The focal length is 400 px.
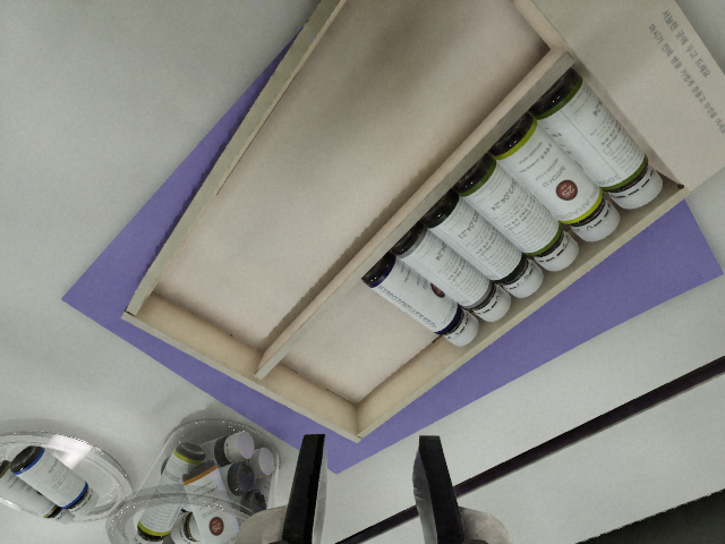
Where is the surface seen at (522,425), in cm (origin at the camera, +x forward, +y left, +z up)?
(32.7, -13.0, -12.5)

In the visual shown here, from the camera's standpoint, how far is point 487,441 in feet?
1.108

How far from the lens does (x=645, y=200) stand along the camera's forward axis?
198mm

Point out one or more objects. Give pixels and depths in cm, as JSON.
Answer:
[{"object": "white bottle", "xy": [446, 214], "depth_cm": 20.1}, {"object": "container", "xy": [245, 469], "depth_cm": 29.7}]

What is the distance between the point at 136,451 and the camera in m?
0.349

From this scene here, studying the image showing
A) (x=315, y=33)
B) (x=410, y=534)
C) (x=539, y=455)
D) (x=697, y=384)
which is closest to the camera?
(x=315, y=33)

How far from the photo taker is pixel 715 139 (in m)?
0.179

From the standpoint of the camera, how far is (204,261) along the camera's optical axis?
0.245 meters

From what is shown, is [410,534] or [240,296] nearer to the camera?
[240,296]

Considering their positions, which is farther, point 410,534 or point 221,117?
point 410,534

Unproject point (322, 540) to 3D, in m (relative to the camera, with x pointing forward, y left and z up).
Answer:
(0.426, 0.043, -0.284)

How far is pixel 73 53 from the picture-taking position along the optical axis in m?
0.190

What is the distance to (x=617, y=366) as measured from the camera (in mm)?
292

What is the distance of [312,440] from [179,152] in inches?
6.56

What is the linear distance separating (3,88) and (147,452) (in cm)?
29.0

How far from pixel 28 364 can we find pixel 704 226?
457 mm

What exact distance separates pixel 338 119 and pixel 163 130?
91mm

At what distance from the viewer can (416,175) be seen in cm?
21.6
